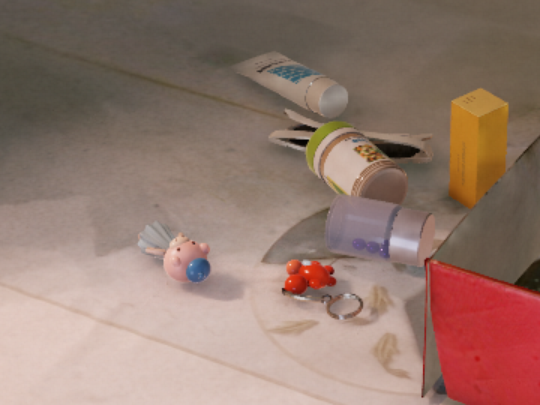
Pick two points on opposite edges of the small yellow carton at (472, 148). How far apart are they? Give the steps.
Real span: about 4.0 cm
Opposite edges: (450, 148), (506, 150)
Span in the image = sqrt((506 - 450)^2 + (150 - 148)^2) = 56 px
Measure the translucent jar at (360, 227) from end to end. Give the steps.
Real span: about 4.7 cm
Opposite edges: (325, 220), (391, 233)
Span in the image = sqrt((391 - 325)^2 + (233 - 220)^2) = 67 px
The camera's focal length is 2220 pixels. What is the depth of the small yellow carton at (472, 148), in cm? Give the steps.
Depth = focal length * real span / span in the image = 2220 * 4.0 / 56 = 158.6 cm
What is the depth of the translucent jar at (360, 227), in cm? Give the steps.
Depth = focal length * real span / span in the image = 2220 * 4.7 / 67 = 155.7 cm
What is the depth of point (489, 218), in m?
1.412
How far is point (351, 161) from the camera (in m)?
1.555
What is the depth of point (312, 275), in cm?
149.0
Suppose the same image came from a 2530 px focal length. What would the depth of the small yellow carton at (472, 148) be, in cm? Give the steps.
Depth = focal length * real span / span in the image = 2530 * 4.0 / 56 = 180.7 cm
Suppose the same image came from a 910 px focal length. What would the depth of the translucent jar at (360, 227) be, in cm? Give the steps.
Depth = focal length * real span / span in the image = 910 * 4.7 / 67 = 63.8 cm
